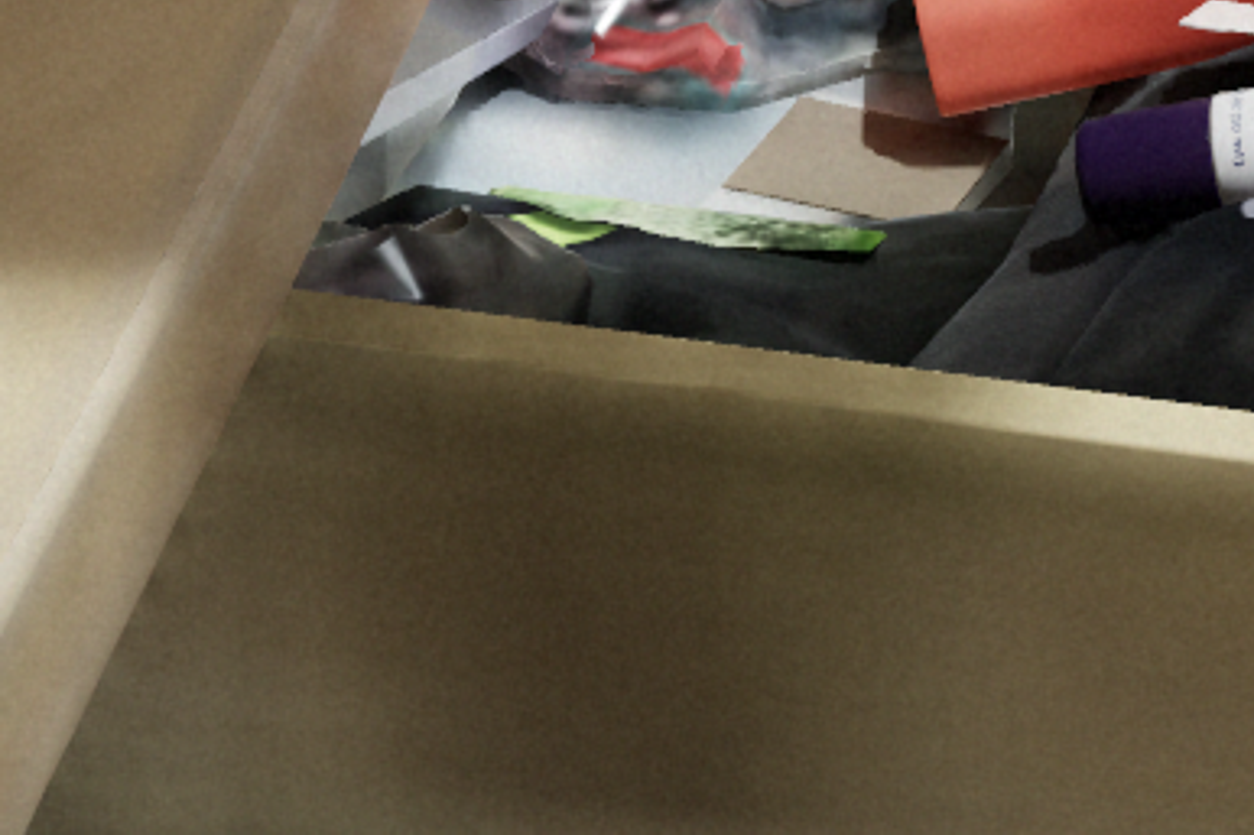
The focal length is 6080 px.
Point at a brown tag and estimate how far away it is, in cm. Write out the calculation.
Position in the image: (878, 164)
Edge pixels: (760, 141), (974, 186)
Size in pixels = √((974 − 760)² + (186 − 141)²) = 219 px
Physical size ≈ 3.5 cm
Depth = focal length × physical size / size in pixels = 6080 × 3.5 / 219 = 97.2 cm
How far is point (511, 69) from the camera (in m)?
0.970
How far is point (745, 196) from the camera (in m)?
0.937
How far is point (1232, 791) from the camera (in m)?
0.771
